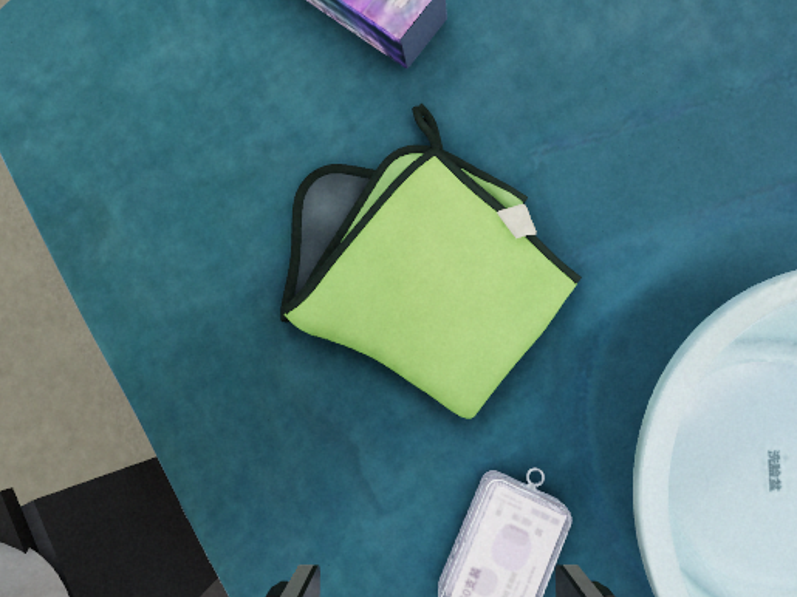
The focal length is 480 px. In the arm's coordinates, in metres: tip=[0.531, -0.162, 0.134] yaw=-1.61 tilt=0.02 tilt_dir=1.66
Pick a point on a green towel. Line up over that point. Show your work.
Green towel: at (441, 234)
Spot straight below the gripper: (430, 475)
Gap right in the picture ~ 0.008 m
Gap up in the picture ~ 0.168 m
Picture right, in the arm's axes = (cos(yaw), sin(yaw)) = (cos(-1.61), sin(-1.61)) = (-0.039, -0.999)
Picture up, in the arm's axes = (-sin(yaw), cos(yaw)) = (0.999, -0.039)
Move = gap right * picture right + gap up * picture up = 0.008 * (-0.039, -0.999) + 0.168 * (0.999, -0.039) = (0.168, -0.015) m
New position = tip + move = (0.531, -0.162) + (0.168, -0.015) = (0.699, -0.177) m
Distance to move = sqrt(0.168**2 + (-0.015)**2) = 0.169 m
Lined up before the move (within 0.02 m)? 0.169 >= 0.02, so no
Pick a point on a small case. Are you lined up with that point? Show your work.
Small case: at (494, 546)
Spot straight below the gripper: (430, 475)
Gap right in the picture ~ 0.040 m
Gap up in the picture ~ -0.037 m
Picture right, in the arm's axes = (cos(yaw), sin(yaw)) = (cos(-1.61), sin(-1.61)) = (-0.039, -0.999)
Picture up, in the arm's axes = (-sin(yaw), cos(yaw)) = (0.999, -0.039)
Move = gap right * picture right + gap up * picture up = 0.040 * (-0.039, -0.999) + (-0.037) * (0.999, -0.039) = (-0.039, -0.039) m
New position = tip + move = (0.531, -0.162) + (-0.039, -0.039) = (0.492, -0.201) m
Distance to move = sqrt((-0.039)**2 + (-0.039)**2) = 0.055 m
Lined up (within 0.02 m)? 0.055 >= 0.02, so no
